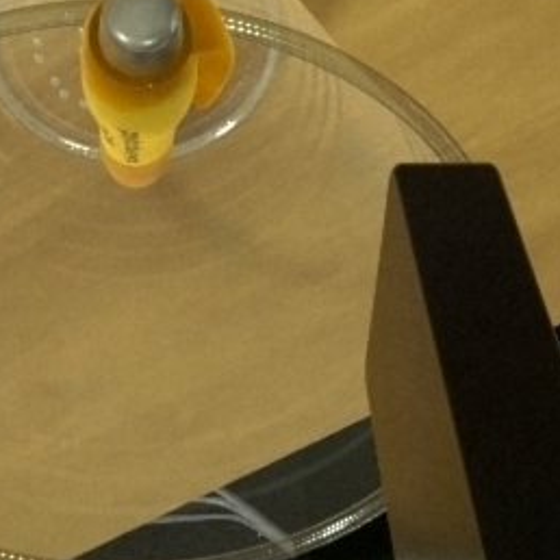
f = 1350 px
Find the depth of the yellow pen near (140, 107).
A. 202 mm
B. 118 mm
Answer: B
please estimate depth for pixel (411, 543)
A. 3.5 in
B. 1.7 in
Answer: A
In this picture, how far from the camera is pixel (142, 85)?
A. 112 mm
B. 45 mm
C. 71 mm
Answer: A
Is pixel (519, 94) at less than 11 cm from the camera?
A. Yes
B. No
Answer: B
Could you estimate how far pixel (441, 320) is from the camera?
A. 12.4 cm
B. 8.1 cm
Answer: B
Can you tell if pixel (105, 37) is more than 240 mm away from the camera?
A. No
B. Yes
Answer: A
